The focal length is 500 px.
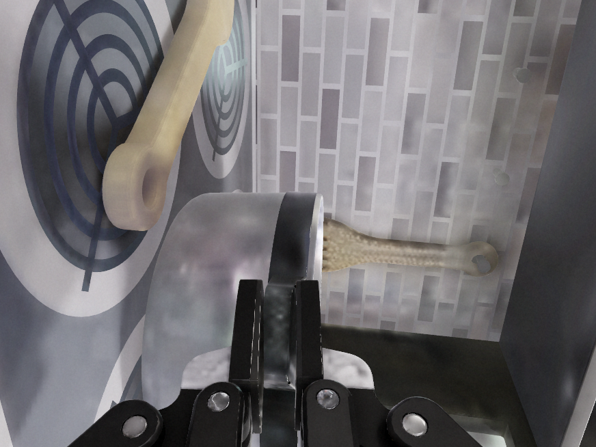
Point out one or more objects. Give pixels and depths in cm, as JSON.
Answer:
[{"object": "wooden utensil", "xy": [359, 245], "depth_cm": 37.4}, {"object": "wooden spoon", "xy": [197, 41], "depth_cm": 18.9}]

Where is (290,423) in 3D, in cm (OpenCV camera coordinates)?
(-0.2, 6.6, 16.5)

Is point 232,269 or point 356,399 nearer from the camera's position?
point 356,399

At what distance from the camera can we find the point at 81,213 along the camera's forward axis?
0.138 meters

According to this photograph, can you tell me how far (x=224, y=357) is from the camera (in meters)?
0.129

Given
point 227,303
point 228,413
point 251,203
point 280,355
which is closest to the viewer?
point 228,413

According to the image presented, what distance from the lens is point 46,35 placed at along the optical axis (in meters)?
0.116

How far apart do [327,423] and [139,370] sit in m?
0.104

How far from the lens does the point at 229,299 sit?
168 mm

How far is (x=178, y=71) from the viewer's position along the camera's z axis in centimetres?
17.7

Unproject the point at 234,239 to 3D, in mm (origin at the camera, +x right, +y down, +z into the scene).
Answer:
(-23, 6, 180)

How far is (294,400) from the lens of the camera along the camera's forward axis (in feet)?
0.534

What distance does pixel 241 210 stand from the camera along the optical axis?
0.636 ft

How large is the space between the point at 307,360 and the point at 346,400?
1.6 cm

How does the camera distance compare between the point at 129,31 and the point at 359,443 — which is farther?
the point at 129,31

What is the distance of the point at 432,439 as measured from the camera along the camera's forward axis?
0.344 ft

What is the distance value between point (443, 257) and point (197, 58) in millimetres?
247

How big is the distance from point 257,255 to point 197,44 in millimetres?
84
